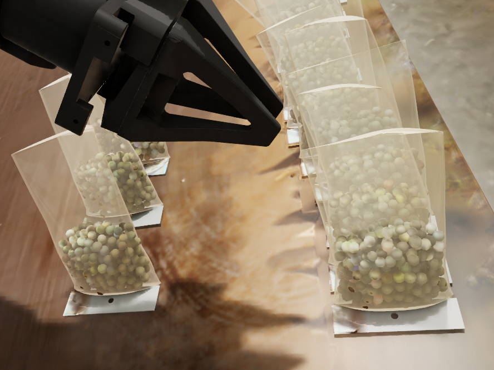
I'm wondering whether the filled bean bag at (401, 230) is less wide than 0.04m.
No
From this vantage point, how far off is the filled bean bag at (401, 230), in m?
0.294m
